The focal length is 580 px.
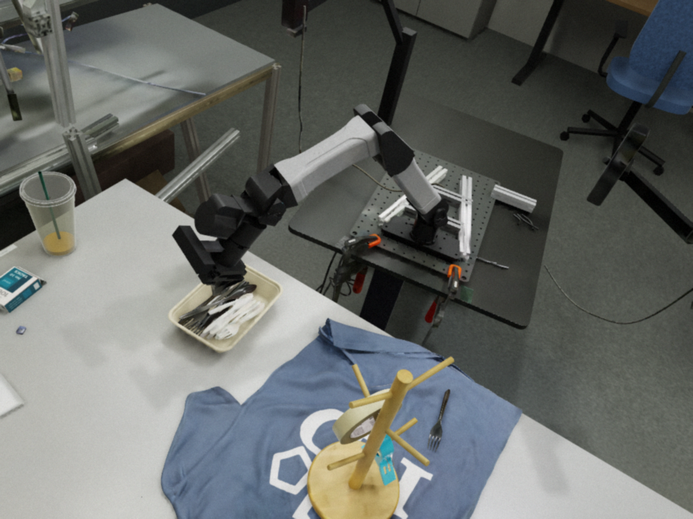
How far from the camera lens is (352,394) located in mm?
1157

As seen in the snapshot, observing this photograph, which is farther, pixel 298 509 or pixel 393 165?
pixel 393 165

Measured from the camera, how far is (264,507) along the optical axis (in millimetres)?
964

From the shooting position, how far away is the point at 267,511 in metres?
0.961

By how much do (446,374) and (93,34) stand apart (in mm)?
1660

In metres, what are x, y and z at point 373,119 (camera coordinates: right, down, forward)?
(0.050, -0.256, 1.065)

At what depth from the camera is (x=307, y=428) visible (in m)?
1.087

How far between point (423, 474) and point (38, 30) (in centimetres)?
124.1

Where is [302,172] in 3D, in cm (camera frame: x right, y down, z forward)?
(-7.6, -14.9, 99.8)

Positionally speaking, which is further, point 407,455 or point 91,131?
point 91,131

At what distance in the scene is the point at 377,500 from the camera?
3.287ft

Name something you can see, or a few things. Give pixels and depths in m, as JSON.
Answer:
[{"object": "plastic cup", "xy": [53, 233], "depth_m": 1.205}, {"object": "black plastic utensil", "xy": [235, 294], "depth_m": 1.246}, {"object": "small teal box", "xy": [26, 286], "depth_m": 1.164}, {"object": "wooden mug tree", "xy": [350, 467], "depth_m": 1.035}, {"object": "light blue clamp", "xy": [386, 450], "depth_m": 0.935}]

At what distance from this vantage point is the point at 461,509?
103.1 cm

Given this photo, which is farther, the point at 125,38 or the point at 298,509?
the point at 125,38

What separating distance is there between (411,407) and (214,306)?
454 millimetres

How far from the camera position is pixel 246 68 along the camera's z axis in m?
2.043

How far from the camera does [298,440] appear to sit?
106.3cm

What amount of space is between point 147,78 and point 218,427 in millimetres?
1261
